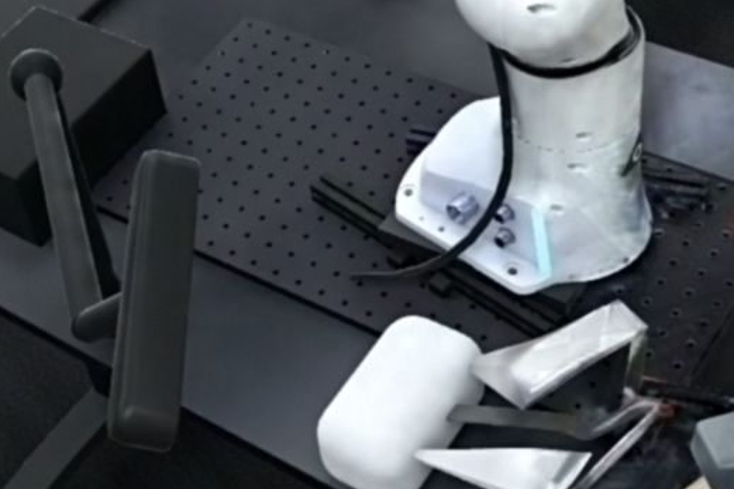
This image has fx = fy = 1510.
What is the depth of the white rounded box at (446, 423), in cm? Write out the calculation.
Physical size ≈ 26.7 cm
Endpoints: (317, 433), (660, 407)
Size in the image = √((660 - 317)² + (433 - 407)²) = 344 px
Depth = focal length × physical size / size in the image = 1510 × 26.7 / 344 = 117.2 cm
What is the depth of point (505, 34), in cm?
103.7
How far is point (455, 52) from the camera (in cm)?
157.6
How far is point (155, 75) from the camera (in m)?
1.538
